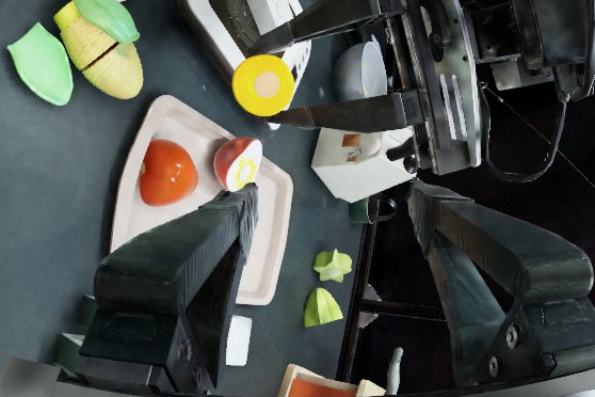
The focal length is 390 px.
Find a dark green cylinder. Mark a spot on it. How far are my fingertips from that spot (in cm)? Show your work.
Where the fingertips would meet: at (332, 189), depth: about 14.9 cm
Dark green cylinder: at (364, 213), depth: about 62.0 cm
Ahead = object depth - fingertip depth = 62.0 - 14.9 = 47.1 cm
Right of the fingertips: about 8.4 cm
Down from the fingertips: about 3.1 cm
Total distance = sqrt(ahead^2 + right^2 + down^2) = sqrt(47.1^2 + 8.4^2 + 3.1^2) = 47.9 cm
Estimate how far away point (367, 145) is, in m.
0.448
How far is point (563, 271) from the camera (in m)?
0.071
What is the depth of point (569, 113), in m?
0.602
